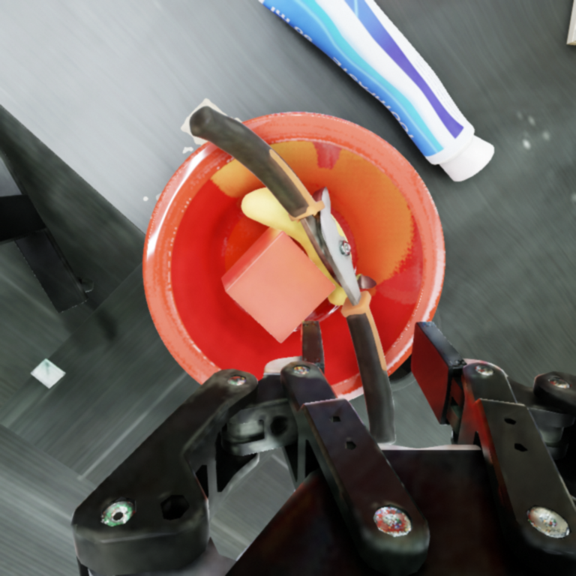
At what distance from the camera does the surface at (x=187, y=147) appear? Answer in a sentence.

I'd say 26.2 cm.

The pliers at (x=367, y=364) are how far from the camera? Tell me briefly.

Estimated at 25.3 cm.

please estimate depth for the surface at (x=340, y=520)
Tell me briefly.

About 7.7 cm from the camera.

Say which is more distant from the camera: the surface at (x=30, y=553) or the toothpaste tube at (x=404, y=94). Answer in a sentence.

The surface at (x=30, y=553) sits farther back.

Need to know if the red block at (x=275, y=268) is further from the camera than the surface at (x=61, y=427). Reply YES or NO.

NO

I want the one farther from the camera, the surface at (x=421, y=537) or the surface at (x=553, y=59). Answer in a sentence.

I think the surface at (x=553, y=59).

